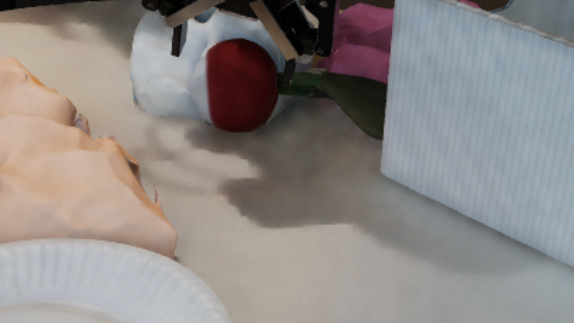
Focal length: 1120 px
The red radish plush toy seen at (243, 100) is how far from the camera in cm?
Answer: Around 91 cm.
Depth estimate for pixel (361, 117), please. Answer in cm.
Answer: Around 94 cm.
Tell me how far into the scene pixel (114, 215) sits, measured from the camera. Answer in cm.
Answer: Around 73 cm.
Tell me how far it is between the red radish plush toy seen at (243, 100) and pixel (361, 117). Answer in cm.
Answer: Around 10 cm.
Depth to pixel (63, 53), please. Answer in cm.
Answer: Around 106 cm.
